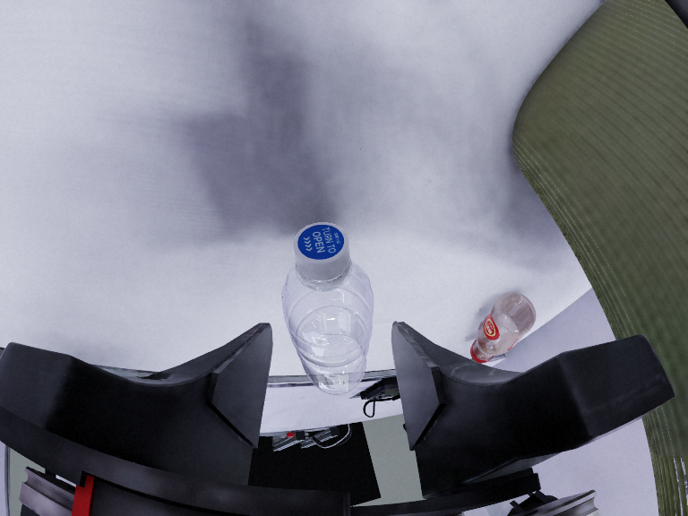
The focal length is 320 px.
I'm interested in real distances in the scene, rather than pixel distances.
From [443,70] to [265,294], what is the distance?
20.5 centimetres

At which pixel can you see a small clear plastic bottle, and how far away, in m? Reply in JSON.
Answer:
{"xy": [504, 328], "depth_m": 0.334}

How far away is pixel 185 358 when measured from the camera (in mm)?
322

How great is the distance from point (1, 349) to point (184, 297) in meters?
0.401

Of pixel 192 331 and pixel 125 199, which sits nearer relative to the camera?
pixel 125 199

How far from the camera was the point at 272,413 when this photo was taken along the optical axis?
0.599 metres

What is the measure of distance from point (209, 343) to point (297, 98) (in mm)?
264

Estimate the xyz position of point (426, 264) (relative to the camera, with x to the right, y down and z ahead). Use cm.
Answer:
(7.2, 0.6, 26.8)

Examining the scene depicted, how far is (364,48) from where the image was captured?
0.118 metres

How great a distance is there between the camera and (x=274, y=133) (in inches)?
5.68

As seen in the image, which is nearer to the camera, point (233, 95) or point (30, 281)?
point (233, 95)

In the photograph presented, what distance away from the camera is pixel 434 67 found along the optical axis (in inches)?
5.13

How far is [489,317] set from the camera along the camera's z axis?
1.190 ft

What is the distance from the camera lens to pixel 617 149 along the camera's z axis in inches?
3.79

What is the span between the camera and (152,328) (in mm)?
258

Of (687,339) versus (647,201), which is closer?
(687,339)

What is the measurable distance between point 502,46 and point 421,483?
0.203 meters

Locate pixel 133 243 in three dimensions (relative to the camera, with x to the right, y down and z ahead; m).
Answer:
(-0.138, -0.010, 0.174)
